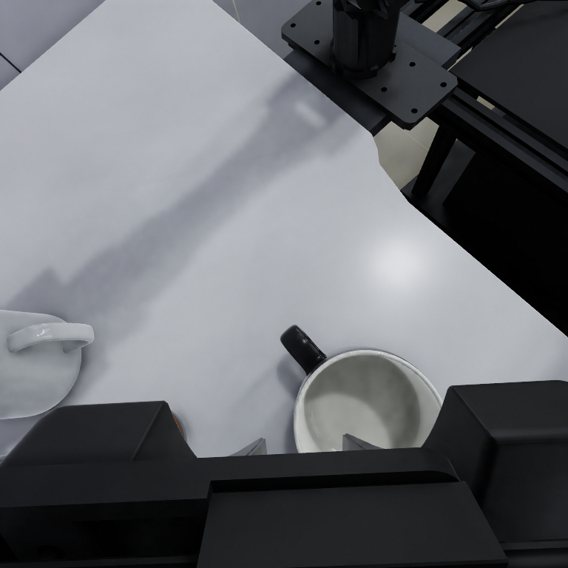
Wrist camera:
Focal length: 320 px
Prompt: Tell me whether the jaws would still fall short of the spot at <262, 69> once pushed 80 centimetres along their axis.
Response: No

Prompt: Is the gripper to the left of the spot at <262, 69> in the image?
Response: No

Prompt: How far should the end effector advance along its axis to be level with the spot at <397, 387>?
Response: The approach-axis offset between the TCP and the spot at <397, 387> is 3.5 inches.

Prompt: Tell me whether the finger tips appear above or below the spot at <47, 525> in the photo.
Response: The finger tips appear above the spot at <47, 525> in the photo.

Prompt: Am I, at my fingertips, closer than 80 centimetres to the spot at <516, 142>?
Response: Yes

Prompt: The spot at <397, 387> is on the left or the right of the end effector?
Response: The spot at <397, 387> is positioned to the gripper's right.

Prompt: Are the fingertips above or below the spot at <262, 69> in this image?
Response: The fingertips appear below the spot at <262, 69> in the image.

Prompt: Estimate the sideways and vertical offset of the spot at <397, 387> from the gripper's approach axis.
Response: To line the gripper up with the spot at <397, 387> in its own frame, it should move 3.1 inches right and 1.8 inches down.

